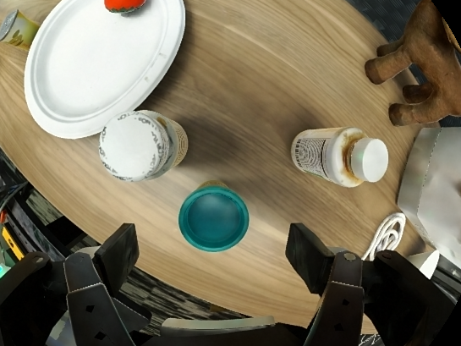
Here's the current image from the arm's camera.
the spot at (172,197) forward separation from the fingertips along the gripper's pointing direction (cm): 7.5
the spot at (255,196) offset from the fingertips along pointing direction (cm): 7.5
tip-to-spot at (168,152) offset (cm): 2.7 left, then 4.7 up, then 1.0 forward
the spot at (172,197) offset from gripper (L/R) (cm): 3.8 left
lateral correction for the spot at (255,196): right
